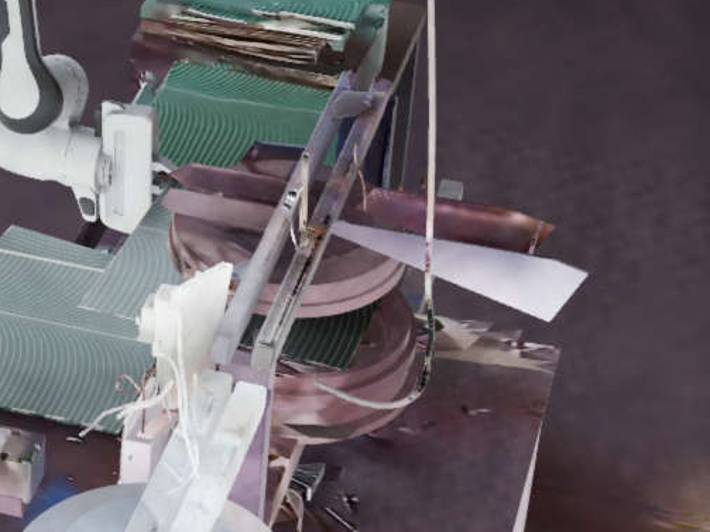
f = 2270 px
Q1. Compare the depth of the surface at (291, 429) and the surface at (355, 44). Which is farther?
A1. It would be the surface at (355, 44).

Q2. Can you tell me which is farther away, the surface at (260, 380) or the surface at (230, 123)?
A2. The surface at (230, 123) sits farther back.

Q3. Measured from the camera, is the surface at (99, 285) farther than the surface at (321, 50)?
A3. No.

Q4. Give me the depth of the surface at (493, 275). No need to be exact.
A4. Estimated at 292 centimeters.

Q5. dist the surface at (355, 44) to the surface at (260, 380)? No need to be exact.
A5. Best guess: 124 centimeters.

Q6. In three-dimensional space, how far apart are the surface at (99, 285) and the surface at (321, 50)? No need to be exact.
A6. The distance is about 94 centimeters.

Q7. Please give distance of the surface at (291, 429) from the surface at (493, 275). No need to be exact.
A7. They're about 34 centimeters apart.

